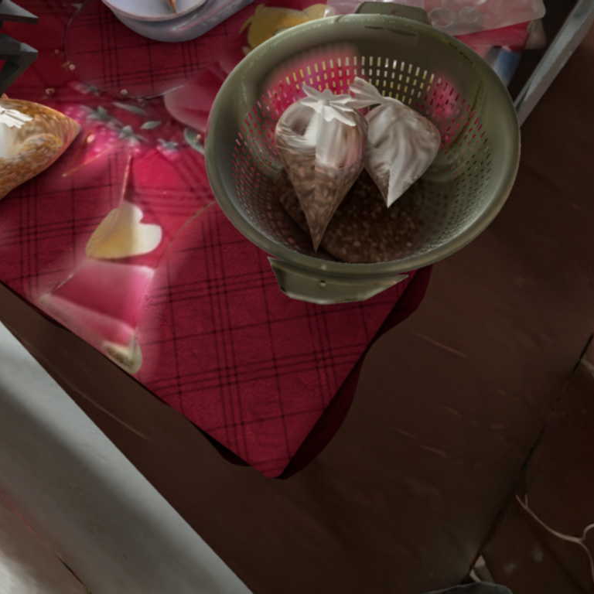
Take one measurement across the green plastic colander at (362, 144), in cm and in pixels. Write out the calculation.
Actual size ≈ 26.2 cm
Opposite edges: (227, 217), (496, 73)
Size in pixels = sqrt((496 - 227)^2 + (217 - 73)^2) = 305 px
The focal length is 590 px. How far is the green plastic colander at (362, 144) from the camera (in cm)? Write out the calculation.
Distance = focal length * actual size / size in pixels = 590 * 26.2 / 305 = 50.7 cm
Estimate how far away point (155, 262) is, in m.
0.562
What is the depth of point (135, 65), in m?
0.647
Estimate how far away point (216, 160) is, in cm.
48.6
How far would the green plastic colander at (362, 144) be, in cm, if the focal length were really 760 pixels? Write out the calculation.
Distance = focal length * actual size / size in pixels = 760 * 26.2 / 305 = 65.3 cm
